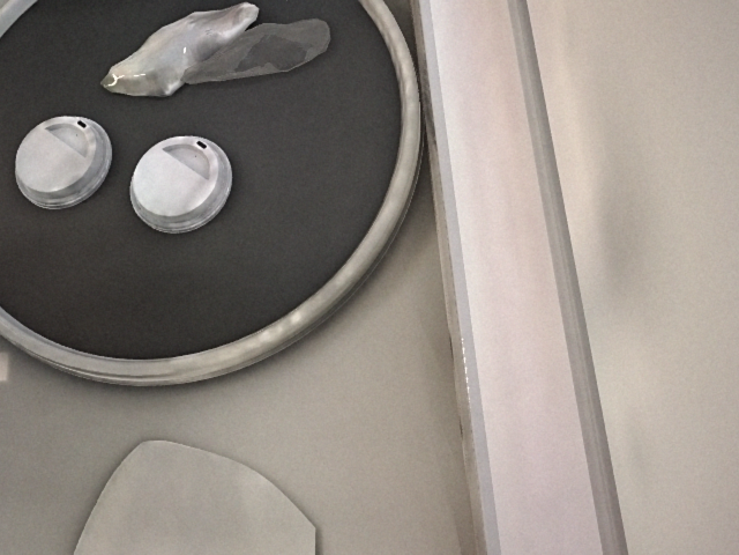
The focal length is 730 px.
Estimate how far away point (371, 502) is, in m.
0.543
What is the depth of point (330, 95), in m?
0.636
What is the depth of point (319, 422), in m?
0.569
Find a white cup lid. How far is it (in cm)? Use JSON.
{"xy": [188, 189], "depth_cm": 60.8}
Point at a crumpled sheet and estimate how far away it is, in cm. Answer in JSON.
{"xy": [207, 53], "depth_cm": 65.5}
